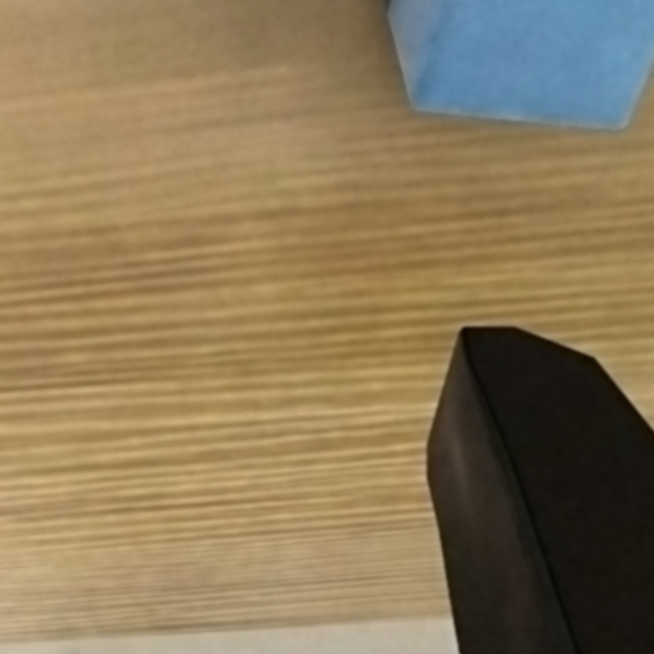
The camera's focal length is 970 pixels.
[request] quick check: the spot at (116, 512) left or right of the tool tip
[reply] left
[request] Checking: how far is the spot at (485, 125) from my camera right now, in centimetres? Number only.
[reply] 16.2
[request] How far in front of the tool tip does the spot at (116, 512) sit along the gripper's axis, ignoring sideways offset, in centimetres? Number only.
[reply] 6.5
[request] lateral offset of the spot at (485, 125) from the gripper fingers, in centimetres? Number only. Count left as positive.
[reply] -5.1
